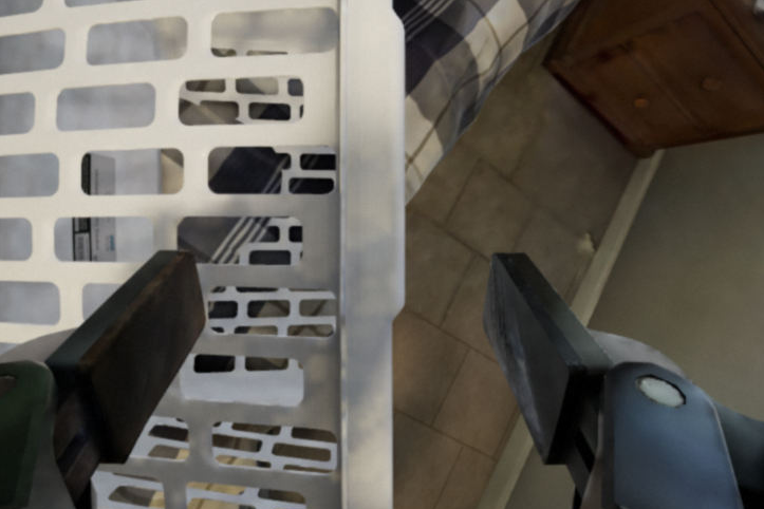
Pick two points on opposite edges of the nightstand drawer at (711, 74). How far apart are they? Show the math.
Actual size ≈ 22.1 cm
Endpoints: (678, 101), (734, 57)
Size in pixels = √((734 − 678)² + (101 − 57)²) = 71 px
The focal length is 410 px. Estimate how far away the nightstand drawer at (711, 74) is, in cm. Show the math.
Distance from the camera = focal length × actual size ÷ size in pixels = 410 × 22.1 ÷ 71 = 127.6 cm
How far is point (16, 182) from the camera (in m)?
0.278
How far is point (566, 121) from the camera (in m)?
1.633
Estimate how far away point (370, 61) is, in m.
0.165
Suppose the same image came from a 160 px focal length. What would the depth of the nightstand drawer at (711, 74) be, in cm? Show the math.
Distance from the camera = focal length × actual size ÷ size in pixels = 160 × 22.1 ÷ 71 = 49.8 cm
